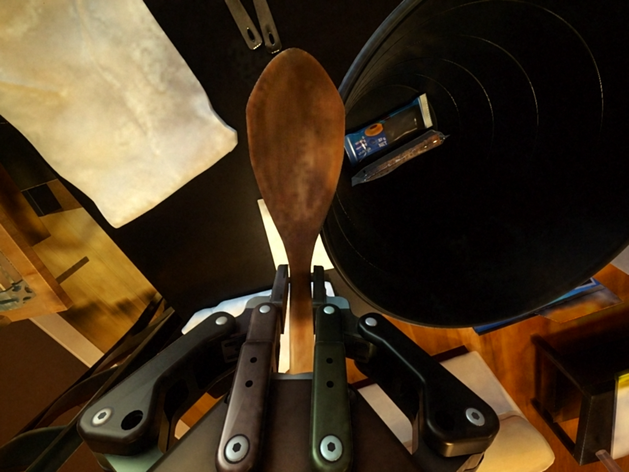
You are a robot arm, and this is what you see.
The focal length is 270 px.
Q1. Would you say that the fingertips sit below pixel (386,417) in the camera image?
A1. No.

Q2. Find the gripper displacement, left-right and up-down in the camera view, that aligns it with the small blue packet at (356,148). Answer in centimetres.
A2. Right: 7.4 cm / up: 3.4 cm.

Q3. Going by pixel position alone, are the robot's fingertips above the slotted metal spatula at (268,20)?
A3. No.

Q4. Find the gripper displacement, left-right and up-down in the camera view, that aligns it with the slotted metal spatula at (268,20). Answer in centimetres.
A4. Left: 5.3 cm / up: 19.5 cm.

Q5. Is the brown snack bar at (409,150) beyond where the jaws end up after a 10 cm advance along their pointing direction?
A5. Yes.

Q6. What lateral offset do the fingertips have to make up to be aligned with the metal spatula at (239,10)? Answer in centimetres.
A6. Left: 8.9 cm.

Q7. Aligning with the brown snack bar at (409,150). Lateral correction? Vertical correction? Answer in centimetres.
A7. Right: 15.4 cm / up: 3.2 cm.

